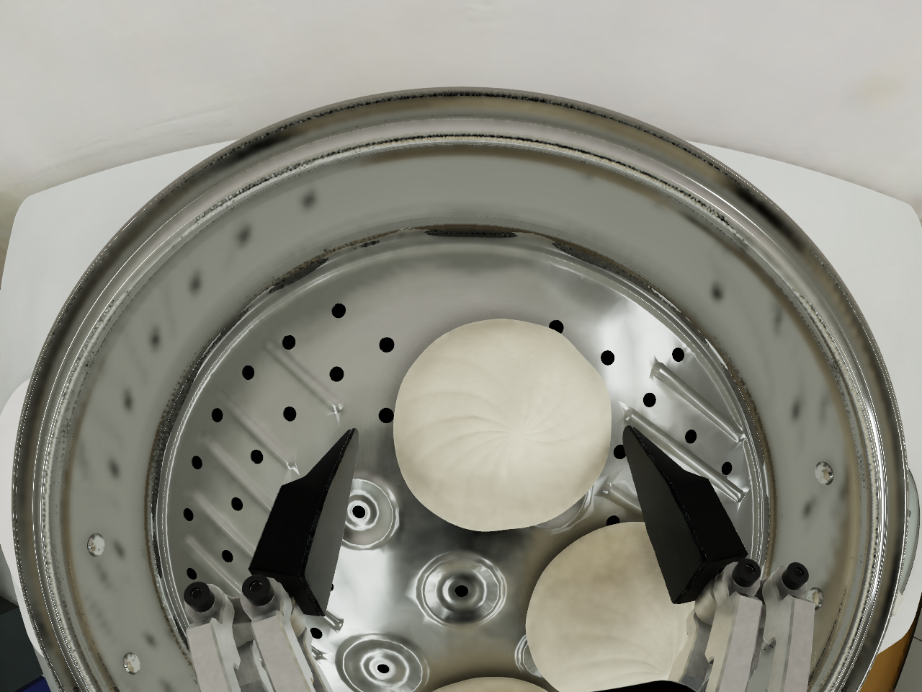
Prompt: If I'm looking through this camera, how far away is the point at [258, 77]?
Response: 281mm

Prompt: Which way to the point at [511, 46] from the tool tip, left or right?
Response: right

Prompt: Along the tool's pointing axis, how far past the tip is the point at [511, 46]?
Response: 228mm

